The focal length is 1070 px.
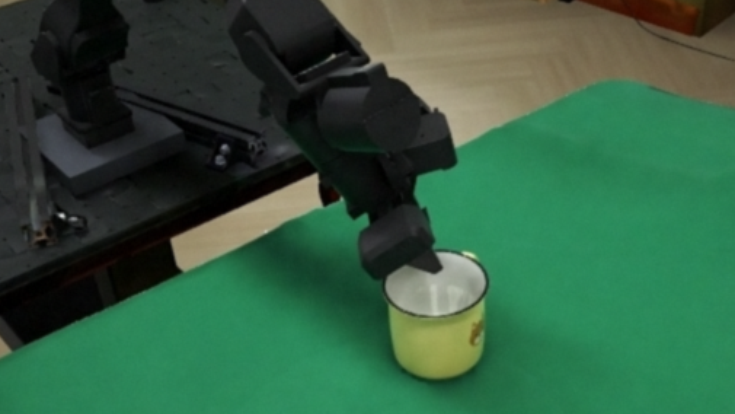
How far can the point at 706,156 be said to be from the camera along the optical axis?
4.033ft

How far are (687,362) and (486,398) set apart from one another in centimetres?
19.3

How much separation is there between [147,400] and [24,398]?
4.51 inches

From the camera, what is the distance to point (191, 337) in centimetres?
104.9

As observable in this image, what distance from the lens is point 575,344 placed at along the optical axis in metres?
1.00

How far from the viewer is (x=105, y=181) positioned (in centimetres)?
120.1

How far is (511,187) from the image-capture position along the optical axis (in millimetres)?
1222

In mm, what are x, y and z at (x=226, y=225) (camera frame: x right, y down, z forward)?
(-321, 43, 2466)

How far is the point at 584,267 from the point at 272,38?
17.08 inches

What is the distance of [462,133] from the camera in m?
2.72

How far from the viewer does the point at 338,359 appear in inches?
39.69

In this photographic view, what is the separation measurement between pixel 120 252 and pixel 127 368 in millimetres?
158

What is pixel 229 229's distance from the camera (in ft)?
8.04

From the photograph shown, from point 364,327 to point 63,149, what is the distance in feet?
1.38

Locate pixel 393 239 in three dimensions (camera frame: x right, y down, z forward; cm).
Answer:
(2.2, 2.7, 86.7)

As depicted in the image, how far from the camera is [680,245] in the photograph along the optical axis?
3.597ft

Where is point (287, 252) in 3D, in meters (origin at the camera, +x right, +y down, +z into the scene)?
(-0.085, 0.049, 1.142)
